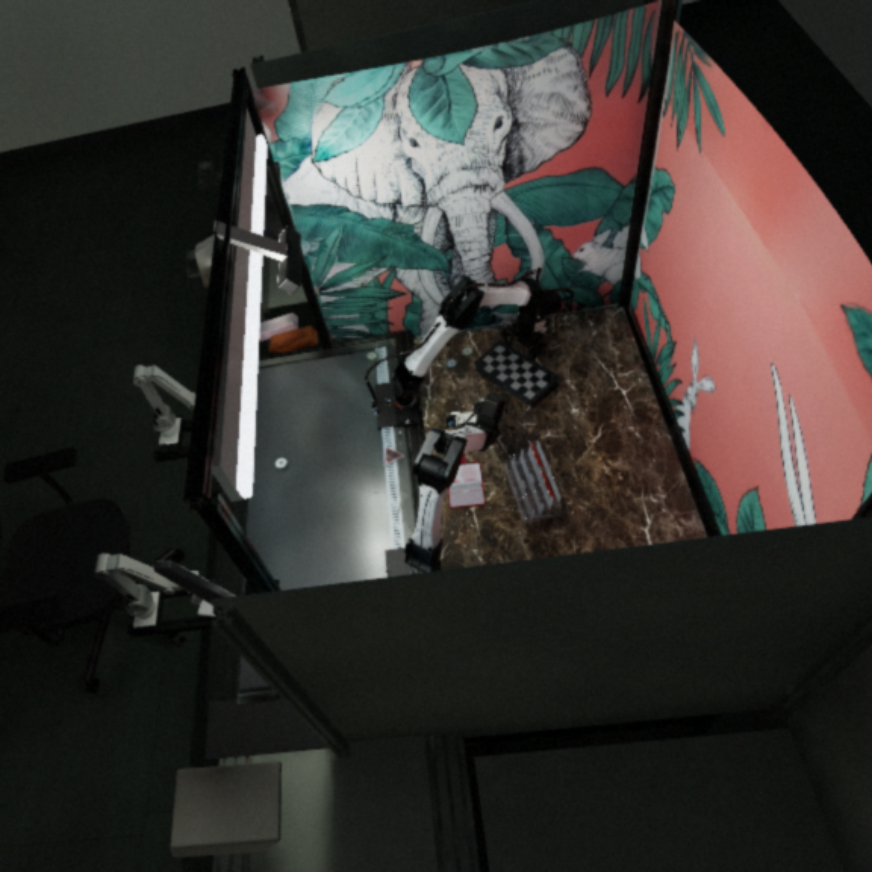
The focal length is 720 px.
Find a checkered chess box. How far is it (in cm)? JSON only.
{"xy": [500, 356], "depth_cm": 232.6}
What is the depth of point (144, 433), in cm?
350.8
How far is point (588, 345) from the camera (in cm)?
233.0
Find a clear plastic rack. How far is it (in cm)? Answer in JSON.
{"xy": [532, 480], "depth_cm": 201.8}
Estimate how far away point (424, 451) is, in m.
1.740
